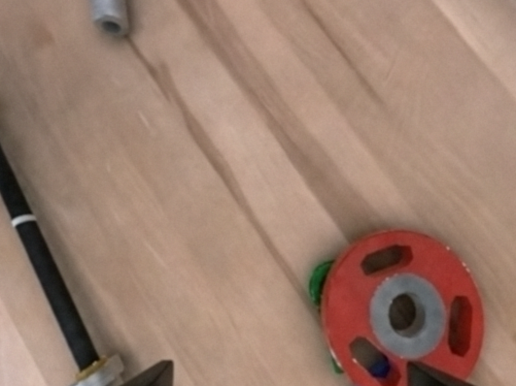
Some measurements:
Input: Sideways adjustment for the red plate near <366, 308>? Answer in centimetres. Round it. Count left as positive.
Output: -5
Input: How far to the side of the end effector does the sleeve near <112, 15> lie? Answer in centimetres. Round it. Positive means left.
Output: 11
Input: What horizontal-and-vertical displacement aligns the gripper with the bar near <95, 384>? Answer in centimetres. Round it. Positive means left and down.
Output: (11, 5)
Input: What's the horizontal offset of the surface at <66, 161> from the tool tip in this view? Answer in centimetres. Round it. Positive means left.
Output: 16
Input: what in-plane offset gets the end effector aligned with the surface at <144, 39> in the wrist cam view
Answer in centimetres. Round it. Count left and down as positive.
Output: (10, -19)
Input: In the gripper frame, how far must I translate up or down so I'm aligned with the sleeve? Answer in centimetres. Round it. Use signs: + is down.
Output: -19
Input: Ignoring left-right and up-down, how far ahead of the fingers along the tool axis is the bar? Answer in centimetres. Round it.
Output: 6
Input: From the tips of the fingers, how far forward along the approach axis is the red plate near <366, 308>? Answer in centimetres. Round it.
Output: 5
